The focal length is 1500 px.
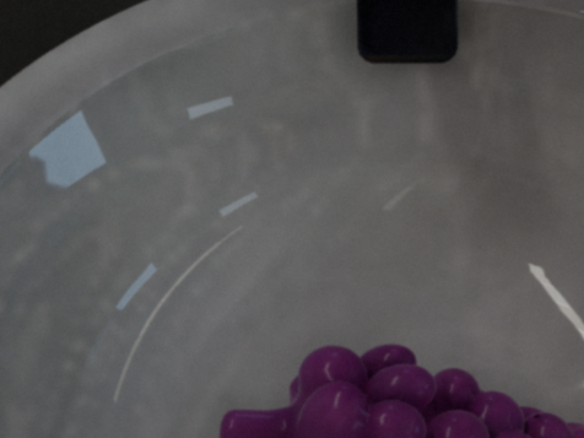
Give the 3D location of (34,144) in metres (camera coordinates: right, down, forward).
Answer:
(-0.055, -0.016, 0.322)

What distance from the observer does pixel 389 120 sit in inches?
14.05

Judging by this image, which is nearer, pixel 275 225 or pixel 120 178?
pixel 120 178

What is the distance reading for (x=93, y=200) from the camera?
0.33 meters

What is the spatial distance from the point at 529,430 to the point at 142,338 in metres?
0.09

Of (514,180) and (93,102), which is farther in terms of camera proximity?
(514,180)

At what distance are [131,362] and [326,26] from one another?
0.292ft

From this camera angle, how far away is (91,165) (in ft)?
1.09

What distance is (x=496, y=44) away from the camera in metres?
0.34

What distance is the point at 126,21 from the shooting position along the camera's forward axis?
0.34m

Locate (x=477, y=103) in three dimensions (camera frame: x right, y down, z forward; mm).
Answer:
(44, -27, 351)

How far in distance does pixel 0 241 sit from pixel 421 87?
0.10 meters

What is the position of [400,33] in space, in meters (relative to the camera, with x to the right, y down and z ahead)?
(0.023, -0.039, 0.319)

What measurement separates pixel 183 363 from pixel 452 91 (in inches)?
3.50

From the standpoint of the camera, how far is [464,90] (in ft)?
1.15

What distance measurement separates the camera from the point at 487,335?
350mm

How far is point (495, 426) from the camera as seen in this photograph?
0.992 feet

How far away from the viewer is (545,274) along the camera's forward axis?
1.159 feet

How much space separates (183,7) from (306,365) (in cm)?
9.1

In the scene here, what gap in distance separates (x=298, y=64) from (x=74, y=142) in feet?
0.18
